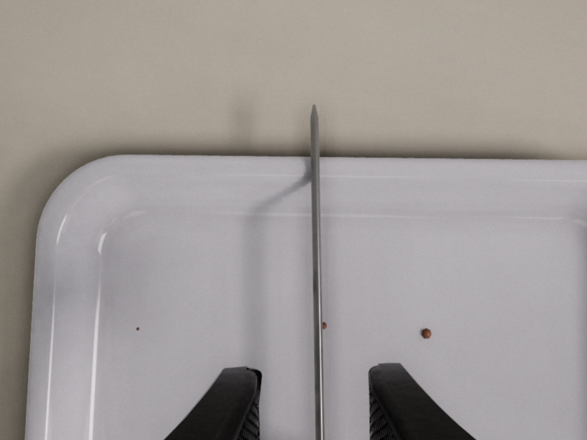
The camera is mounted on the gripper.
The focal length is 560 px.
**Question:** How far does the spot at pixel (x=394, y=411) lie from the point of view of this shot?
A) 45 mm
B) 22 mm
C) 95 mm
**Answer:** C

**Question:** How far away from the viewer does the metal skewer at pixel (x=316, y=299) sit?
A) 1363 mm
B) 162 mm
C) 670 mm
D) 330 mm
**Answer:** B

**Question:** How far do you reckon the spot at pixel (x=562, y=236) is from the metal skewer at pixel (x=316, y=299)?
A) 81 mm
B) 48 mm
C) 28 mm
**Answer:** A

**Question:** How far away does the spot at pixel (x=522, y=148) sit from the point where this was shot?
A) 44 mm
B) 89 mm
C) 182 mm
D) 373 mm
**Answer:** C

